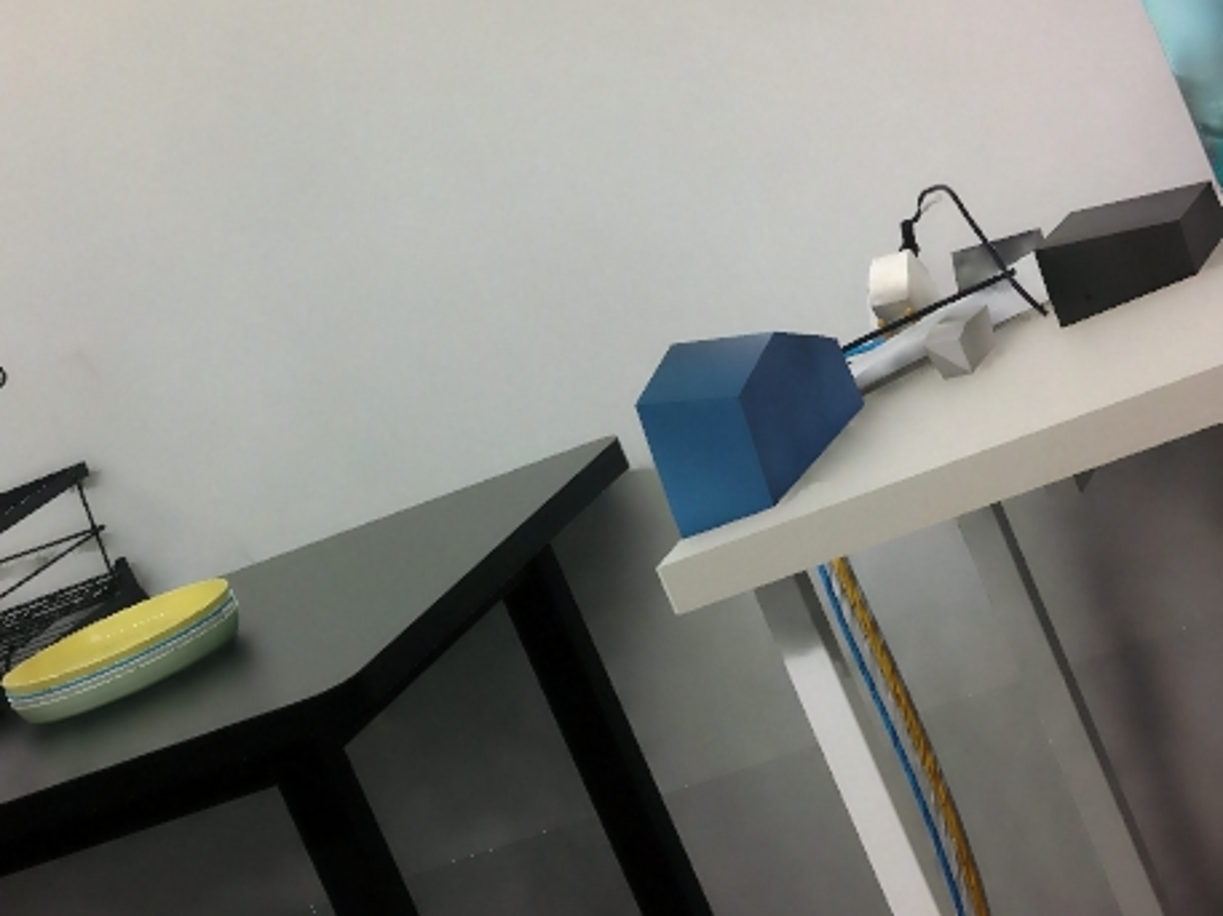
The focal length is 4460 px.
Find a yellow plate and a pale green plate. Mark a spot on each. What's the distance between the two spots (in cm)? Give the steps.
Yellow plate: at (30, 673), depth ≈ 334.8 cm
Pale green plate: at (228, 630), depth ≈ 326.4 cm
Difference across the image ≈ 15.5 cm
Depth difference = 334.8 - 326.4 = 8.4 cm
Straight-line distance = √(difference across the image² + depth difference²) = √(15.5² + 8.4²) = 17.6 cm
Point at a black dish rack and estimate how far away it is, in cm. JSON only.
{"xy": [57, 486], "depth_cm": 361.4}
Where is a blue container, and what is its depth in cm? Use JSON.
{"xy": [707, 451], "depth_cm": 288.0}
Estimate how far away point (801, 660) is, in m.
2.88
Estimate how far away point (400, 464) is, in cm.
357.0
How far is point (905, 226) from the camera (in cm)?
326.3
